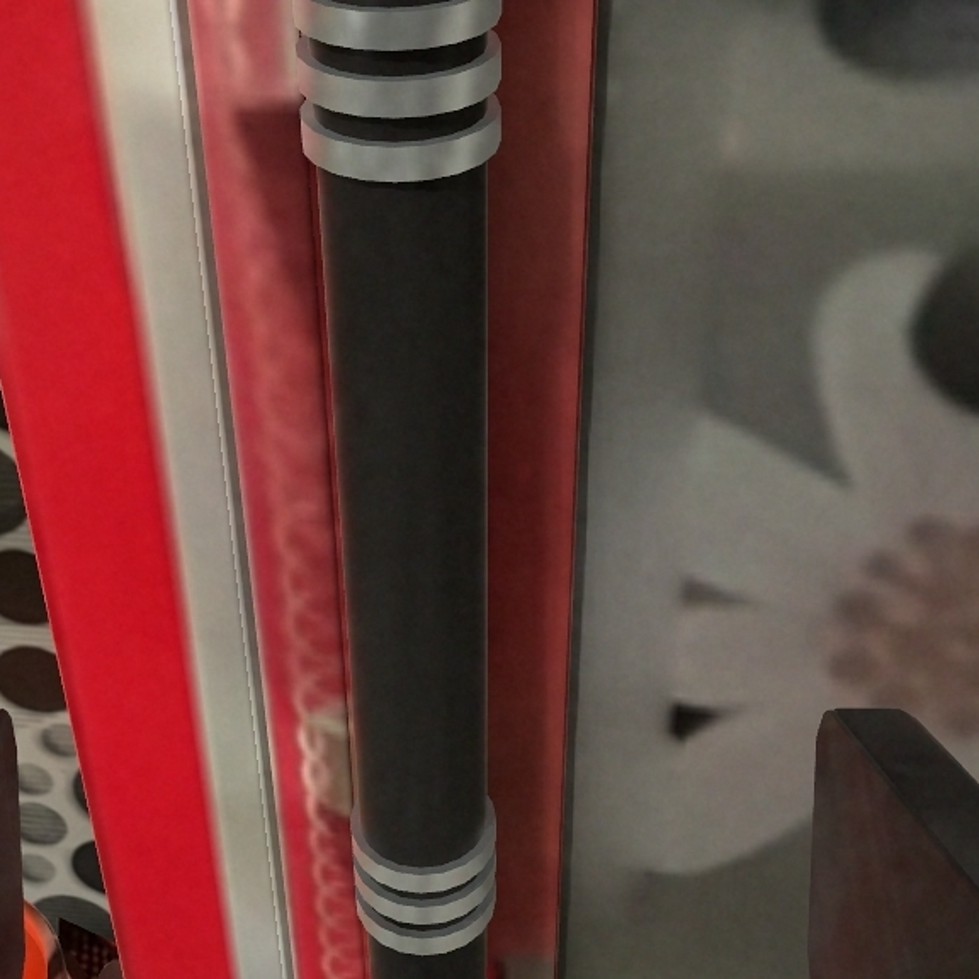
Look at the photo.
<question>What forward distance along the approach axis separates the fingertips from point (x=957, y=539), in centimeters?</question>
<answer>The forward offset of point (x=957, y=539) from the gripper's fingertips along the gripper's axis is 6.2 centimeters.</answer>
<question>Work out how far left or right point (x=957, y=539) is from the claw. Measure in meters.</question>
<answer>Measured sideways from the fingers, the position of point (x=957, y=539) is 0.060 meters to the right.</answer>
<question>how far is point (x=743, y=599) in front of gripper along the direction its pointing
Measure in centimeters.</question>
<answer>In the gripper's forward direction, the gap from the tips to point (x=743, y=599) measures 6.9 centimeters.</answer>
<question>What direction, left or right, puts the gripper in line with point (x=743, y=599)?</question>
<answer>From the hand's current position, point (x=743, y=599) is to the right.</answer>
